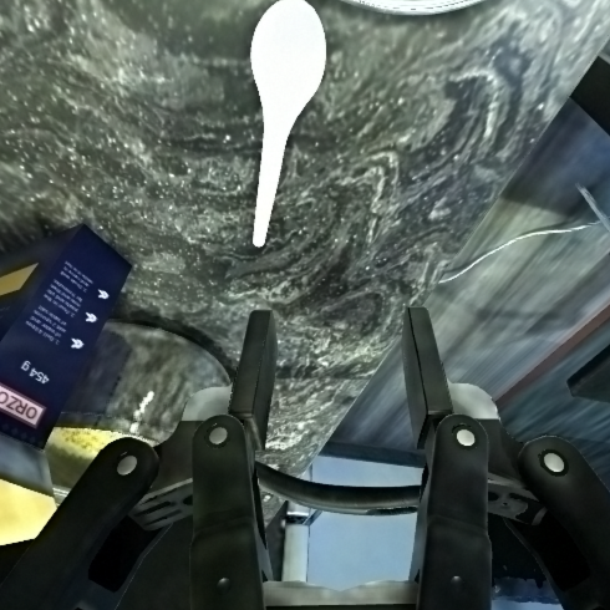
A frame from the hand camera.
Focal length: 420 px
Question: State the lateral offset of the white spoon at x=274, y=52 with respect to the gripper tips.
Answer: Close to 3.0 centimetres to the left.

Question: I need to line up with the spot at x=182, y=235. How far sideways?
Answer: Maybe 10.3 centimetres to the left.

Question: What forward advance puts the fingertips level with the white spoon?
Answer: 11.8 centimetres along the approach axis.

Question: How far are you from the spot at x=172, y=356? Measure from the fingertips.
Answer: I estimate 21.8 centimetres.

